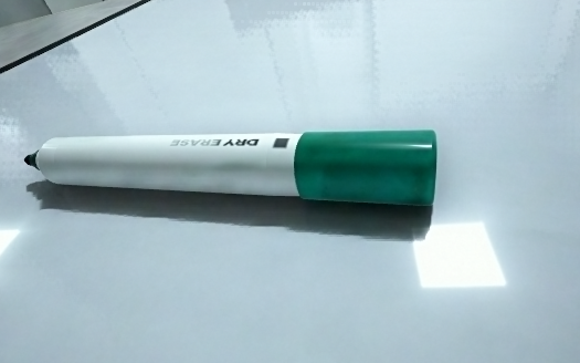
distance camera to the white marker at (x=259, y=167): 0.097m
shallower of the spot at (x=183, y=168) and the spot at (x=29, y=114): The spot at (x=183, y=168)
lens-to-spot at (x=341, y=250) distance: 0.088m
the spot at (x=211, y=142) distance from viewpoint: 0.105m
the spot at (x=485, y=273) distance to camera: 0.077m
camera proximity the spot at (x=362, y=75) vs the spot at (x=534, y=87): The spot at (x=534, y=87)
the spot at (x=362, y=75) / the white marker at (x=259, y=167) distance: 0.078m
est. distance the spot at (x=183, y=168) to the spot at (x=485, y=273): 0.083m
